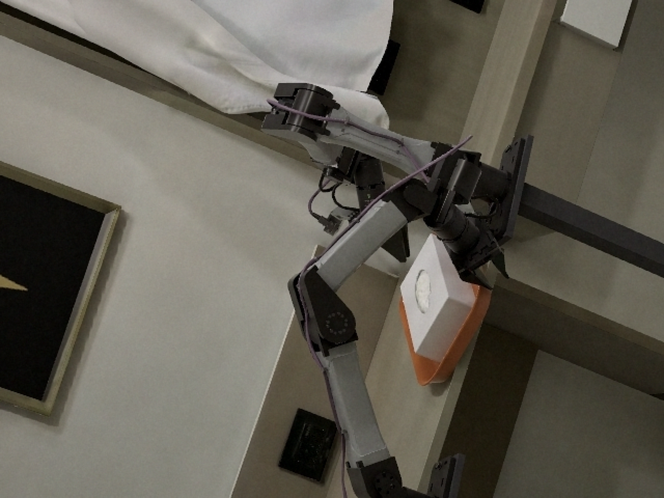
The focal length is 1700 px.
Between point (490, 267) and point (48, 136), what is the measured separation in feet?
2.972

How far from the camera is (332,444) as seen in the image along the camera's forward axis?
3369 millimetres

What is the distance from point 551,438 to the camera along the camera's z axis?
353.6 cm

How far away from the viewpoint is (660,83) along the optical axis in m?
3.730

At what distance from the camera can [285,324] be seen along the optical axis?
133.17 inches

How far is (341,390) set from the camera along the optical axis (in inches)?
105.94

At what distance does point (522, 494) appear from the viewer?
349.9 cm

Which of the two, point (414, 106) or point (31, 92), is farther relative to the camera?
point (414, 106)

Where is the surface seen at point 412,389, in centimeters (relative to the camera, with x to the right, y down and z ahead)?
(14.8, 25.9, 312.7)

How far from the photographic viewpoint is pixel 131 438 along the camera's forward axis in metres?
3.254

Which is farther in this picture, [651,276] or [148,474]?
[651,276]

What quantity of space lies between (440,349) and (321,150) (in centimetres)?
43.7

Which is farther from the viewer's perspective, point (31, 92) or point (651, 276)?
point (651, 276)

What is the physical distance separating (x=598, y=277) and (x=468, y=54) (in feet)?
1.803

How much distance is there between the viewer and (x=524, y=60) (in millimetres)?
3361

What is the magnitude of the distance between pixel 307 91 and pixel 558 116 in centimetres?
65.9

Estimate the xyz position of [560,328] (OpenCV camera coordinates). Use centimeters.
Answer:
(44.7, 15.5, 331.5)
